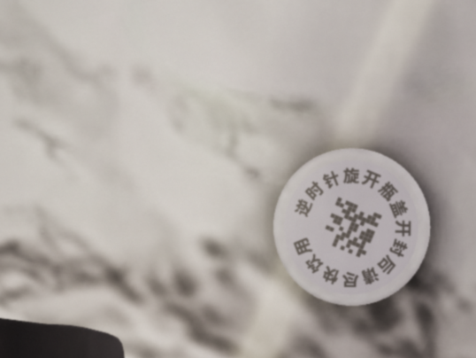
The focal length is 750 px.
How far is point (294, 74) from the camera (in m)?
0.149
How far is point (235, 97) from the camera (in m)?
0.151
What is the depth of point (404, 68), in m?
0.148
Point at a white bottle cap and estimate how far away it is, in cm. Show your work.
Position in the image: (326, 243)
Opposite edges: (273, 227), (429, 227)
Size in pixels = 429 - 273 = 156 px
True size ~ 2.9 cm
Distance from the camera = focal length * true size / size in pixels = 750 * 2.9 / 156 = 13.9 cm
